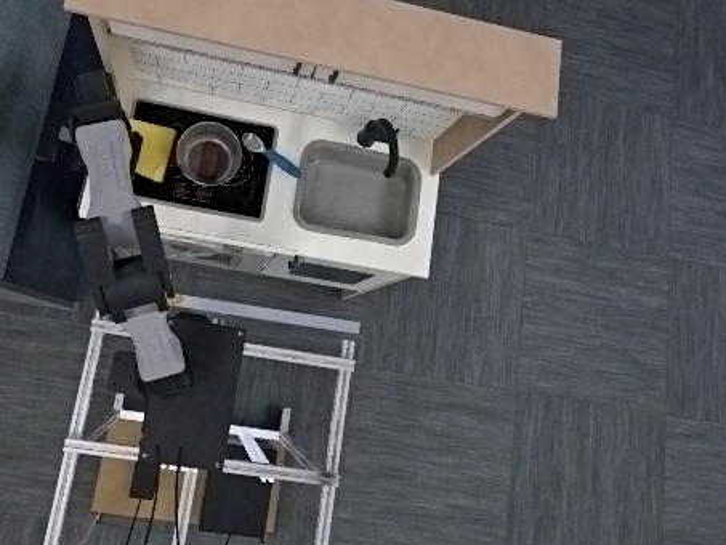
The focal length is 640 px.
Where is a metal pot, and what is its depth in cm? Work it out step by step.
Position in the image: (229, 169)
Endpoints: (176, 153), (242, 153)
Span in pixels = 242 - 176 = 66 px
Actual span ~ 12.0 cm
Depth = focal length * actual span / span in pixels = 640 * 12.0 / 66 = 116.4 cm
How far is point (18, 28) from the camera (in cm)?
109.8
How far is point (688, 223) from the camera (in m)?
2.135
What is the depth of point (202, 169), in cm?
117.0
